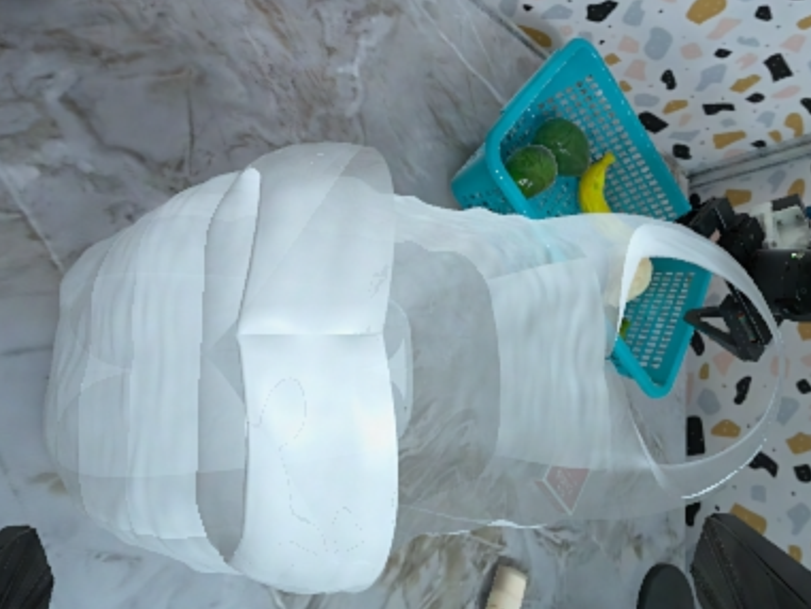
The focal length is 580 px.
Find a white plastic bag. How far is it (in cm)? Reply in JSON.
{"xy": [343, 335], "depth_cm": 13.7}
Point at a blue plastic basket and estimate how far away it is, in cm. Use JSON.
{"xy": [490, 165], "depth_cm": 52.9}
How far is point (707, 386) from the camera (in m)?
0.90
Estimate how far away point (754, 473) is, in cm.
80.9
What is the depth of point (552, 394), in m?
0.41
